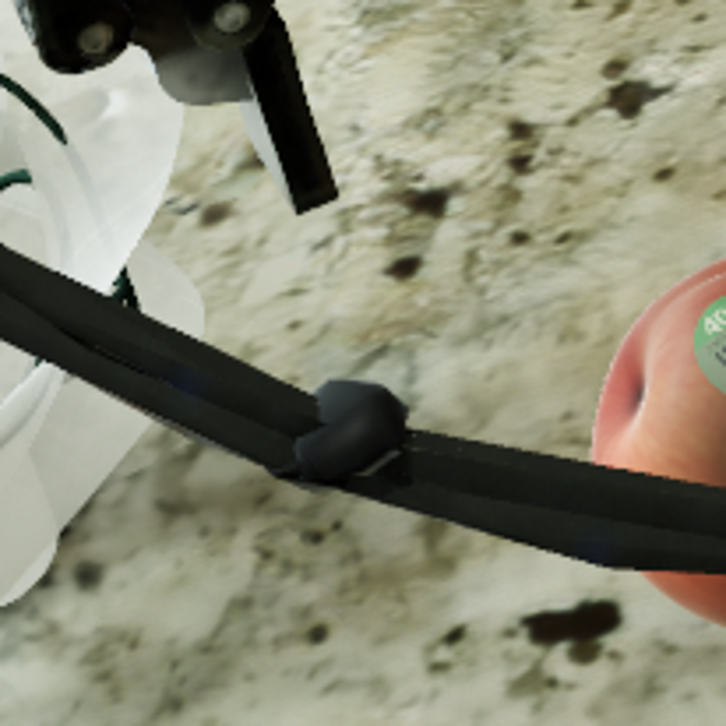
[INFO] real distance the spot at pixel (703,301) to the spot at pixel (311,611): 4.2 inches.
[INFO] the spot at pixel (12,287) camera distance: 12.0 inches.
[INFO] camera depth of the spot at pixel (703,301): 21.3 inches.
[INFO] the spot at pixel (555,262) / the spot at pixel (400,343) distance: 1.3 inches.
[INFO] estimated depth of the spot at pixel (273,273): 26.7 inches.
